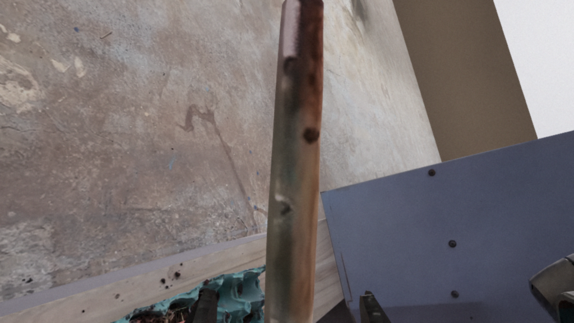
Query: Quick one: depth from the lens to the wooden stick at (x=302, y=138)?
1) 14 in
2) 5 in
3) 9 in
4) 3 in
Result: 2) 5 in
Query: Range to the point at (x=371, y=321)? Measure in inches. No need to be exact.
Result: 4 in
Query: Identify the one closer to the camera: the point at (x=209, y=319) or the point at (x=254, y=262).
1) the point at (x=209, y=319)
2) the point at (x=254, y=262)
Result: 1) the point at (x=209, y=319)
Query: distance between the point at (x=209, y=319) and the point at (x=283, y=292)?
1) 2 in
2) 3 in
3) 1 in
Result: 1) 2 in
